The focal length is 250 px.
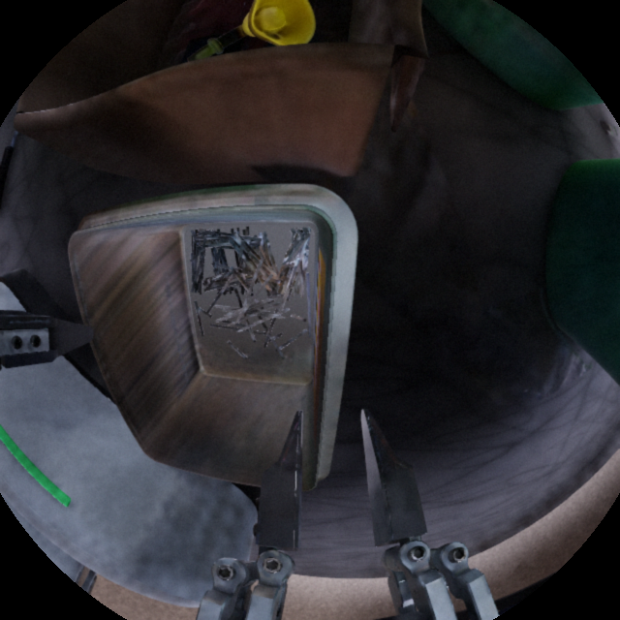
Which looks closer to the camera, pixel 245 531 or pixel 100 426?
pixel 100 426

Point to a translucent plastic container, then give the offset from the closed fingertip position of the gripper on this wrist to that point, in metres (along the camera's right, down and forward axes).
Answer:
[231,433], offset (-0.080, 0.064, 0.089)

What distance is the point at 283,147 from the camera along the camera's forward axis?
3.77 inches

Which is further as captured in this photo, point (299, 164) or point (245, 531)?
point (245, 531)

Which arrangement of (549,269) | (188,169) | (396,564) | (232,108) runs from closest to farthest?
(396,564), (232,108), (188,169), (549,269)

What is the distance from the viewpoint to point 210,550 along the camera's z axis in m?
0.137

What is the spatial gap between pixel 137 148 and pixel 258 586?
0.559 ft

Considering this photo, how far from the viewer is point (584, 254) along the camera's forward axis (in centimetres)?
12.9

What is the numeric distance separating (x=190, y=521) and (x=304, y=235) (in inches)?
10.79

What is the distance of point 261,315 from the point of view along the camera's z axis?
8.74 inches

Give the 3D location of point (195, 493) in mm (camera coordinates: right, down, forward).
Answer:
(-109, 174, 173)

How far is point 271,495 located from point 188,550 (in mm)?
184

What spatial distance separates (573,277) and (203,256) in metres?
0.374

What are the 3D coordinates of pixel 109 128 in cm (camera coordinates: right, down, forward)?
(-8.4, -7.6, 5.9)

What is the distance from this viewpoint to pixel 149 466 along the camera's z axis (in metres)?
0.163

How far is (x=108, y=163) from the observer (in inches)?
3.91

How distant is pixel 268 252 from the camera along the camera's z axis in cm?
20.4

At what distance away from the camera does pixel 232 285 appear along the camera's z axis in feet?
0.701
